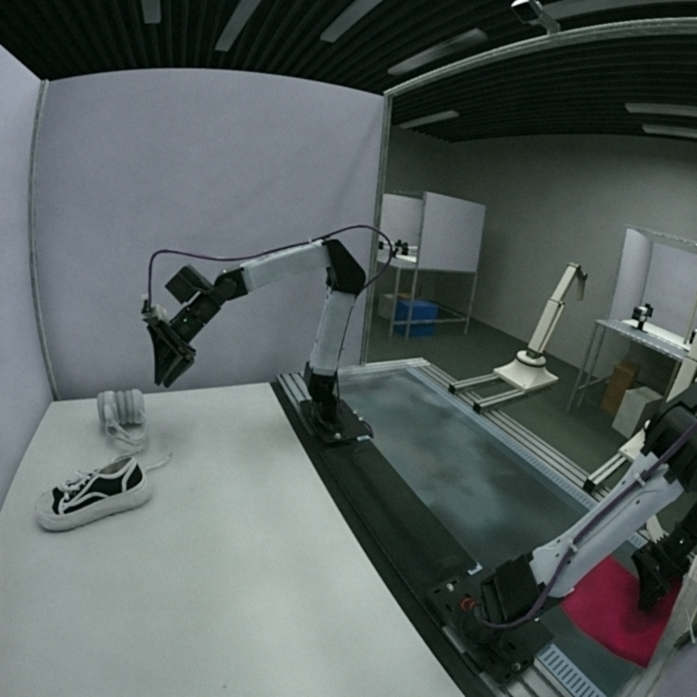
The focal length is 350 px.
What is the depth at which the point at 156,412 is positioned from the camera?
0.819 m

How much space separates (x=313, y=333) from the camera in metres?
1.116

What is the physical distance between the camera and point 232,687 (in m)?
0.270

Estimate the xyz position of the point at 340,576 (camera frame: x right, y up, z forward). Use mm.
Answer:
(-12, -355, 467)

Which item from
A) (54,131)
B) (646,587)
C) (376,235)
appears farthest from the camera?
(376,235)

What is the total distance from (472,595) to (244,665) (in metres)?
0.345

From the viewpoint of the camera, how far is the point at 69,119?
22.48 inches

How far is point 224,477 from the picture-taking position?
2.122ft

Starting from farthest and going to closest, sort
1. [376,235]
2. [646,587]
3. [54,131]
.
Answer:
[376,235] → [54,131] → [646,587]

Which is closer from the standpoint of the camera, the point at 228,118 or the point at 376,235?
the point at 228,118

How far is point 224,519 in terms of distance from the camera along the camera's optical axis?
0.545 metres

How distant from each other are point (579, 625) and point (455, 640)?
0.211m

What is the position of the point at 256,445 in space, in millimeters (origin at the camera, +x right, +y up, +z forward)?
(-209, -222, 760)

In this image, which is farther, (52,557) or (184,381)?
(184,381)

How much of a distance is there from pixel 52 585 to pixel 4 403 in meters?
0.428

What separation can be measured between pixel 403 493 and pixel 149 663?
549 millimetres

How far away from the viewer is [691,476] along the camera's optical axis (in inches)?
8.20

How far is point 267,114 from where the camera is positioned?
803mm

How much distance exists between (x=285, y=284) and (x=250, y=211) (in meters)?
0.240

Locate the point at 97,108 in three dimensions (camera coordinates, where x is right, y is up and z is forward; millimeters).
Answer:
(-660, 632, 597)

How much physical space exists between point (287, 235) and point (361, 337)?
1.428 ft

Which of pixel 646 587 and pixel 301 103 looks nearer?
pixel 646 587

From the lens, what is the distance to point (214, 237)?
87.6cm
